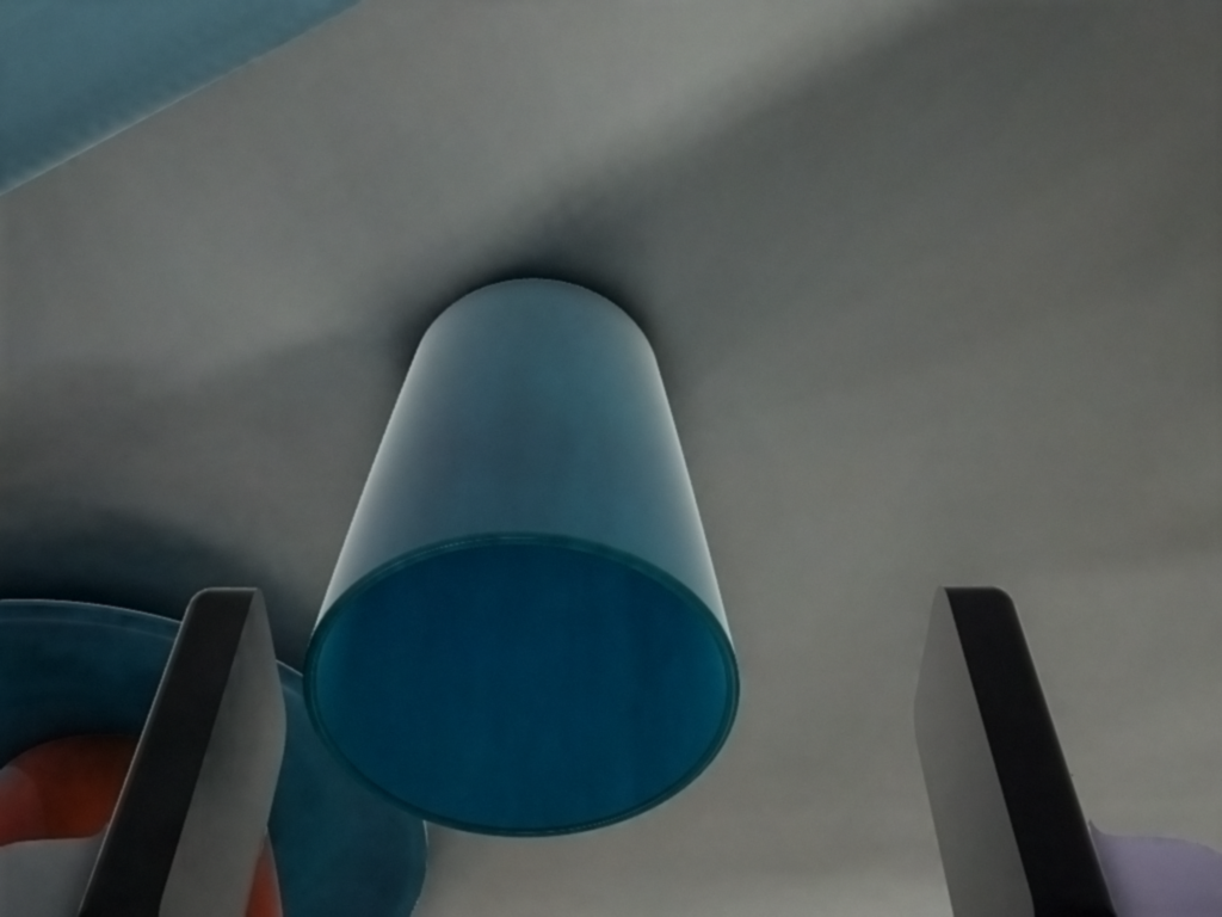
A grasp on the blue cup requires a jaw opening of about 0.038 m.
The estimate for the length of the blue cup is 0.058 m.
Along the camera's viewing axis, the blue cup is 0.171 m out.
